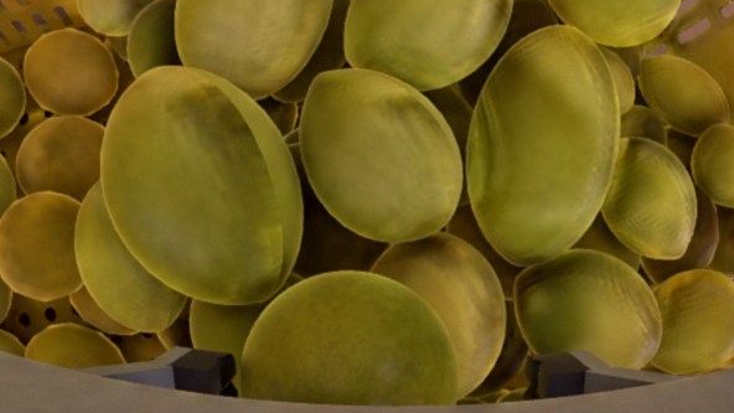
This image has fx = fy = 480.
Relative to the end effector, pixel [489, 237] falls on the right.
For the tool tip to get to the lemon at [371, 127], move it 0.3 cm left, 6.4 cm up and 1.6 cm forward.
The camera is separated from pixel [489, 237] by 15.8 cm.
